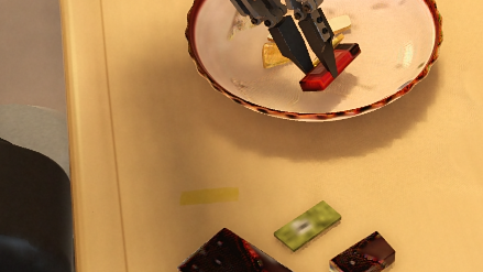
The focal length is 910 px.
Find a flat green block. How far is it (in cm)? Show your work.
Location: (293, 230)
Edge pixels: (282, 243), (333, 209)
Size in pixels = √((333 − 282)² + (243 − 209)²) = 61 px
Actual size ≈ 5.2 cm
Distance = focal length × actual size ÷ size in pixels = 910 × 5.2 ÷ 61 = 77.6 cm
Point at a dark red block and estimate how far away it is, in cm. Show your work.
Location: (320, 79)
Edge pixels: (305, 91), (326, 71)
Size in pixels = √((326 − 305)² + (91 − 71)²) = 29 px
Actual size ≈ 2.5 cm
Distance = focal length × actual size ÷ size in pixels = 910 × 2.5 ÷ 29 = 78.4 cm
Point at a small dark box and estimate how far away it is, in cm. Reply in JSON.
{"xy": [351, 270], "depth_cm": 69.5}
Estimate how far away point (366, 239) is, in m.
0.712
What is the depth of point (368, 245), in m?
0.709
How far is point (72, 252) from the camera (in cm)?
90.3
